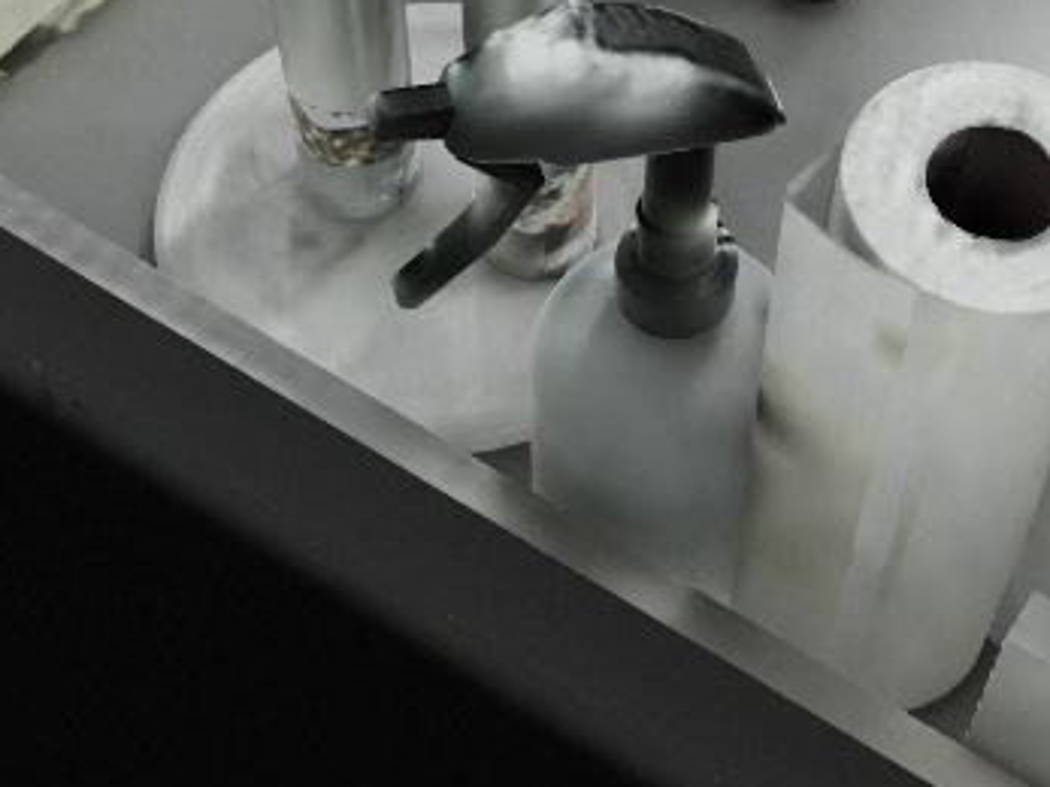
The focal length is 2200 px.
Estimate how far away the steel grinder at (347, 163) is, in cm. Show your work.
True size ≈ 5.5 cm
Edge pixels: (293, 142), (413, 188)
Size in the image = √((413 - 293)² + (188 - 142)²) = 129 px
Distance = focal length × true size / size in the image = 2200 × 5.5 / 129 = 93.8 cm
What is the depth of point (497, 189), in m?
0.64
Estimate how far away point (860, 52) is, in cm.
100.0
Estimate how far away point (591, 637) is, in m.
0.77
